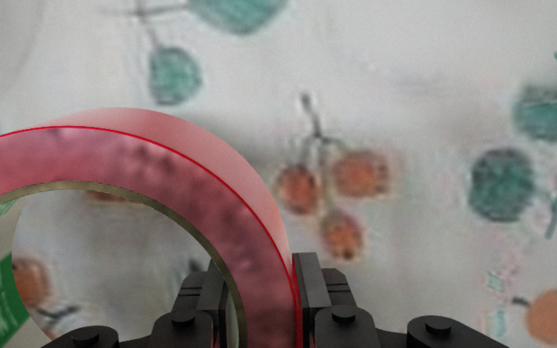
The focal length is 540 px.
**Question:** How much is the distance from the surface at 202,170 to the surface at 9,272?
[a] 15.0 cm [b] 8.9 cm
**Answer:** b

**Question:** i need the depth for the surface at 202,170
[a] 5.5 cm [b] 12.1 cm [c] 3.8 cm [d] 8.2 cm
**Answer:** b

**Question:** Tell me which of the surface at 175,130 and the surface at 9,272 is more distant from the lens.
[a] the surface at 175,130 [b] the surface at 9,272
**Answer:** b

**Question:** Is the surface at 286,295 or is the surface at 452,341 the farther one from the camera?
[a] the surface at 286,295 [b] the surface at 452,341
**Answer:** a

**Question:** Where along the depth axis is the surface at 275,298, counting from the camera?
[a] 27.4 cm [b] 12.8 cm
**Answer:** b

